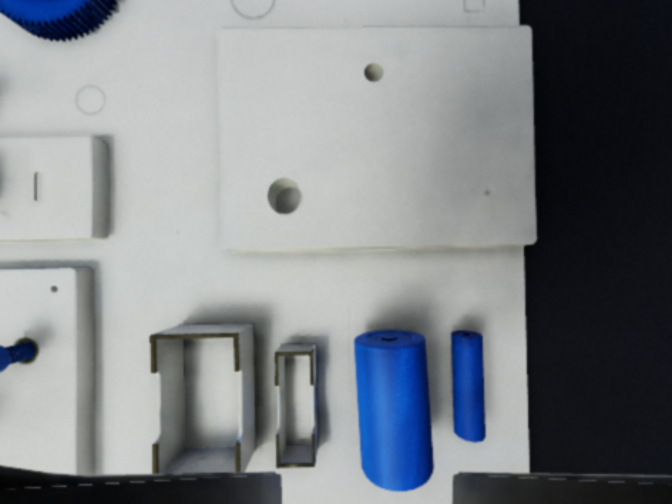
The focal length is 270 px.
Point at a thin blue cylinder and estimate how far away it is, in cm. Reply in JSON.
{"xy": [467, 429], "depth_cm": 12.8}
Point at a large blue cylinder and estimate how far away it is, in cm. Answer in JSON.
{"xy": [393, 393], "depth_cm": 10.9}
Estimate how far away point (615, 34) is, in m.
0.15
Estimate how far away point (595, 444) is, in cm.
14.8
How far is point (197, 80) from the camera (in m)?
0.14
